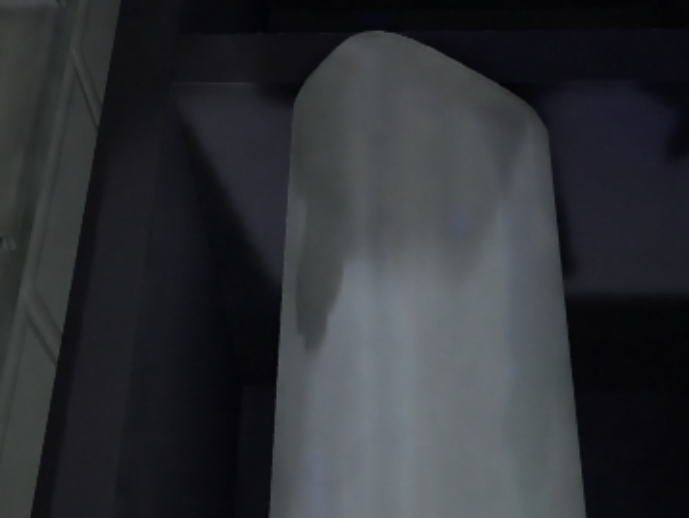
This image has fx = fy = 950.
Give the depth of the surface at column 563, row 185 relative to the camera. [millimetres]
It's about 316 mm away.

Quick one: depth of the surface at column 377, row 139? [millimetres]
It's roughly 235 mm from the lens.

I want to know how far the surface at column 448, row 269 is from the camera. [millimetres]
The camera is 225 mm from the surface at column 448, row 269.

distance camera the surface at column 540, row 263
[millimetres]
247 mm, roughly.

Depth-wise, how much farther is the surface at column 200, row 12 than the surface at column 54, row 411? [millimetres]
That's about 108 mm.

